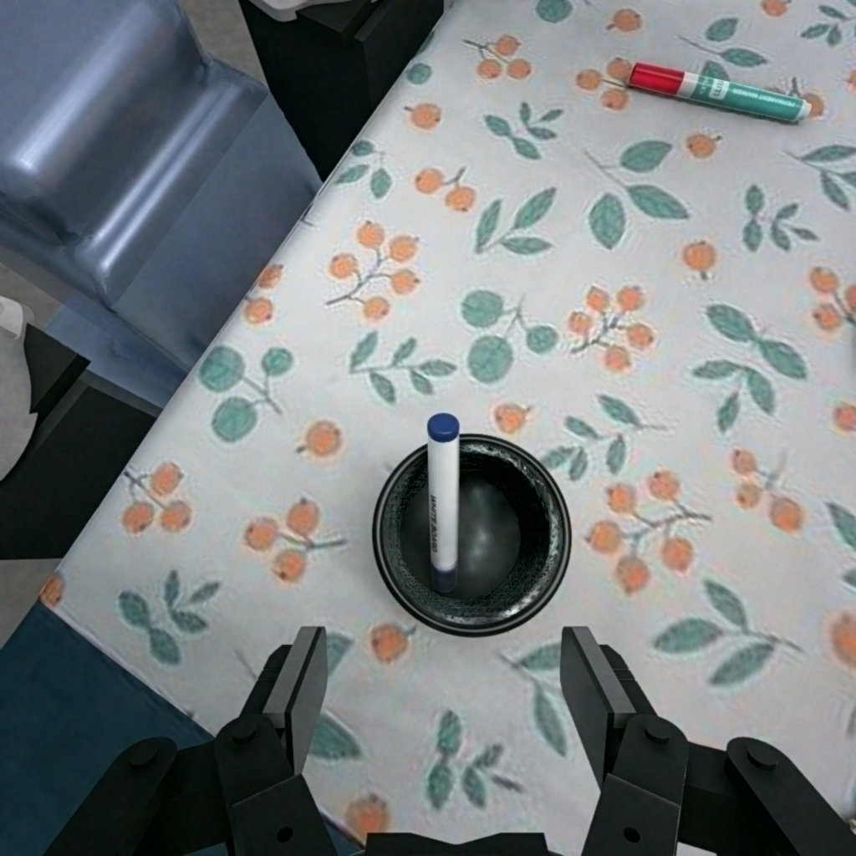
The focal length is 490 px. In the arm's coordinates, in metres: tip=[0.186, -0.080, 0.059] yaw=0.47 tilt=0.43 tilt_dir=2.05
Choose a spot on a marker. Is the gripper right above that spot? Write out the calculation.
Marker: pixel (447, 554)
Spot straight below the gripper: (439, 621)
Gap right in the picture ≈ 0.005 m
Gap up in the picture ≈ 0.028 m
Picture right, in the arm's axes = (cos(yaw), sin(yaw)) = (cos(0.47), sin(0.47)) = (0.892, 0.453)
Picture up, in the arm's axes = (-sin(yaw), cos(yaw)) = (-0.453, 0.892)
Move = gap right * picture right + gap up * picture up = 0.005 * (0.892, 0.453) + 0.028 * (-0.453, 0.892) = (-0.008, 0.027) m
Target = tip + move = (0.186, -0.080) + (-0.008, 0.027) = (0.178, -0.053) m
Distance to move = sqrt((-0.008)^2 + 0.027^2) = 0.028 m
Lined up (within 0.02 m)? 0.028 >= 0.02, so no
